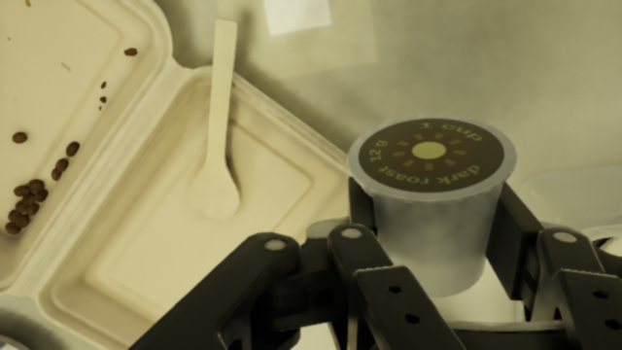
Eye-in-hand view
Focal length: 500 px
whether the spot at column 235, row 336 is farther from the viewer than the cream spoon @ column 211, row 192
no
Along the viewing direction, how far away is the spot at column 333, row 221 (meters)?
0.142 meters
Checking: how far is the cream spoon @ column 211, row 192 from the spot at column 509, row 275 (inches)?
9.5 inches
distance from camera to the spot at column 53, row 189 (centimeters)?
35.0 centimeters
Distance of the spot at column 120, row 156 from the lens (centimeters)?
30.4 centimeters
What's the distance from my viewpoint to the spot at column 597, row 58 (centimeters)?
31.2 centimeters
